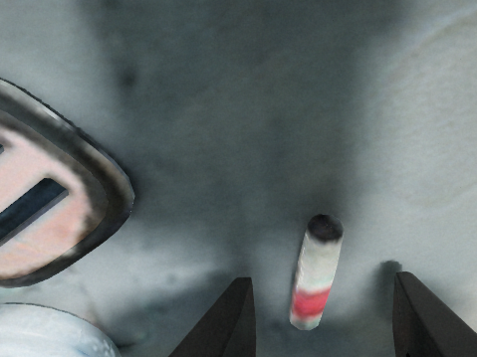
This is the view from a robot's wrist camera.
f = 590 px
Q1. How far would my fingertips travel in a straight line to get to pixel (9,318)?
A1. It measures 65 millimetres.

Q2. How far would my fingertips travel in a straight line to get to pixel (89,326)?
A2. It measures 54 millimetres.

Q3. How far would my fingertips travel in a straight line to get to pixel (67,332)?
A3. It measures 56 millimetres.

